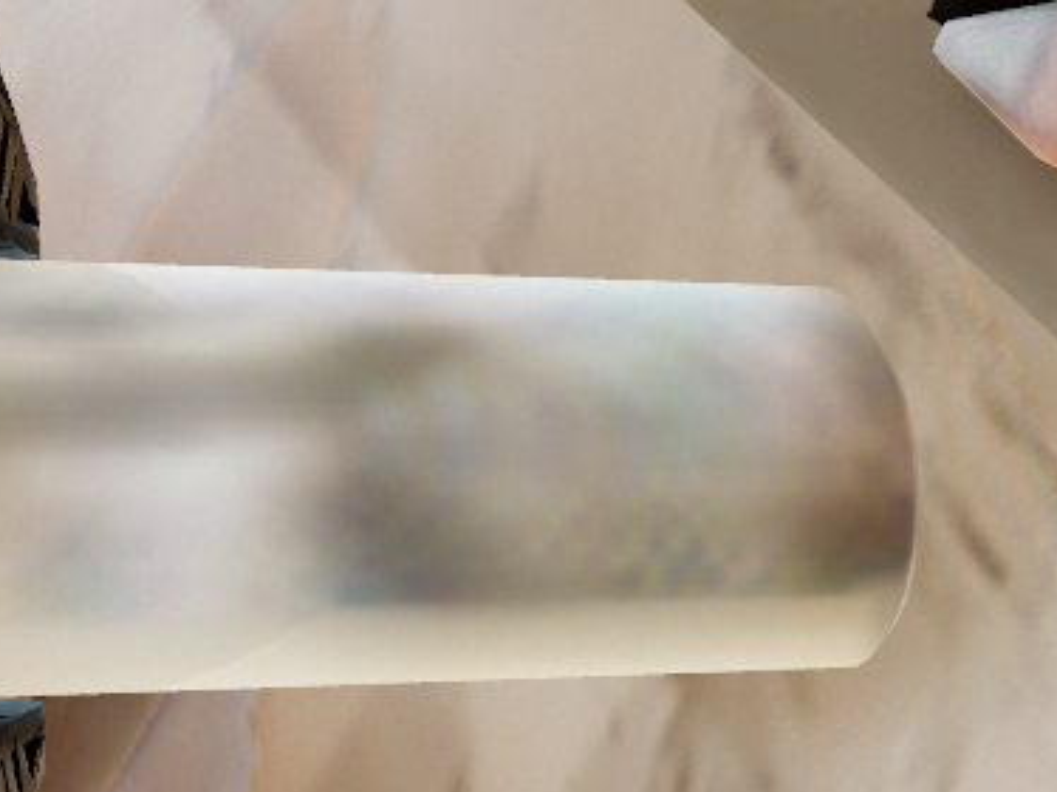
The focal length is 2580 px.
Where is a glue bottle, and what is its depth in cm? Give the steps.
Location: (784, 533)
Endpoints: (370, 271), (370, 683)
Size in pixels = 683 - 271 = 412 px
True size ≈ 3.1 cm
Depth = focal length * true size / size in pixels = 2580 * 3.1 / 412 = 19.4 cm
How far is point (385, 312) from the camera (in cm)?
19.3
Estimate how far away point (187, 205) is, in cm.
51.8
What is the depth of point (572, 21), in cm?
43.7
